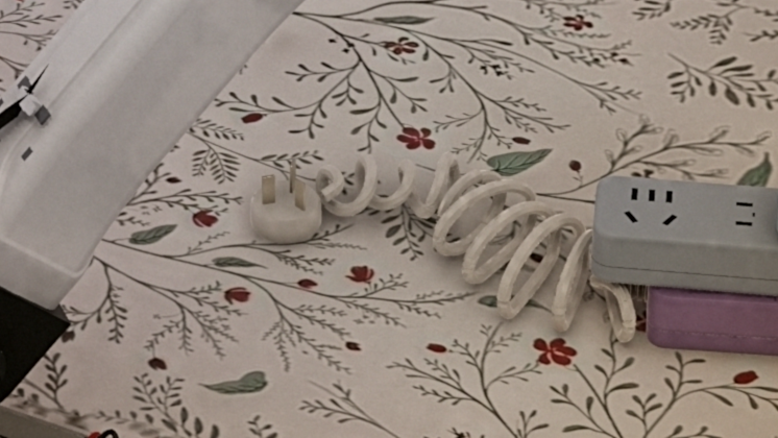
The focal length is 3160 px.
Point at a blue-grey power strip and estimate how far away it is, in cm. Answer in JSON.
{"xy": [714, 236], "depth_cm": 133.6}
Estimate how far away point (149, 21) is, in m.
1.162
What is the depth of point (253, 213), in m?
1.428
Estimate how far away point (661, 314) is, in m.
1.355
